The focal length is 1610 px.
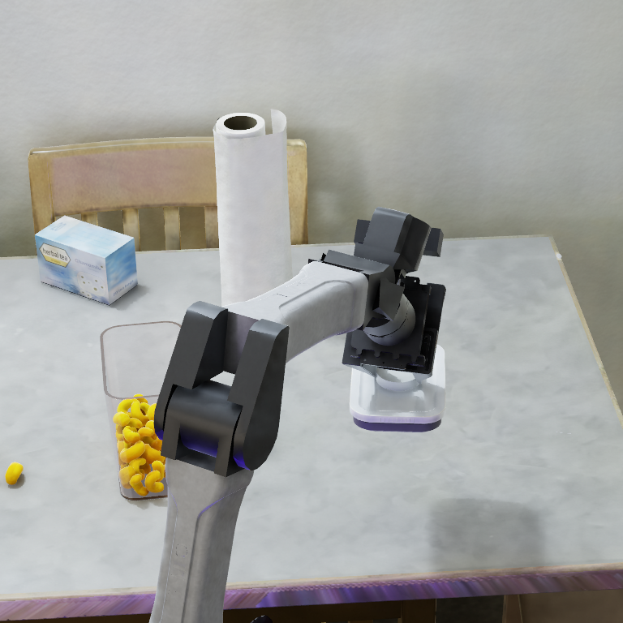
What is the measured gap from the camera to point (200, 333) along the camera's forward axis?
1.377 m

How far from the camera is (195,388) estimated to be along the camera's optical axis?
4.519ft

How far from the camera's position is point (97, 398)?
2093 millimetres

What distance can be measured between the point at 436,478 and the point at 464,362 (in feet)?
0.832

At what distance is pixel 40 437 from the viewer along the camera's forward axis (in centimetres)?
202.3

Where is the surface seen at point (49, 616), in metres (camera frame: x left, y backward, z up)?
(0.290, -1.788, -0.337)

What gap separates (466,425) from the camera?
2.034 m

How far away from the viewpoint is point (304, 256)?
2.394m

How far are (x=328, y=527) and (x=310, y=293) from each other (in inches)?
19.06

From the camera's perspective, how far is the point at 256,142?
83.15 inches

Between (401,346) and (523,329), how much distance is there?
0.543m

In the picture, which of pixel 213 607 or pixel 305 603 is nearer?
pixel 213 607

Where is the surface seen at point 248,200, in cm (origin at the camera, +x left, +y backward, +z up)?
(8.4, -215.5, 14.8)

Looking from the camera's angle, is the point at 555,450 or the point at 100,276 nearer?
the point at 555,450

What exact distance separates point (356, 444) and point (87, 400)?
36.1cm

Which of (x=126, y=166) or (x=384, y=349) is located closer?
(x=384, y=349)

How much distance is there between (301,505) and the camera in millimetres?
1903
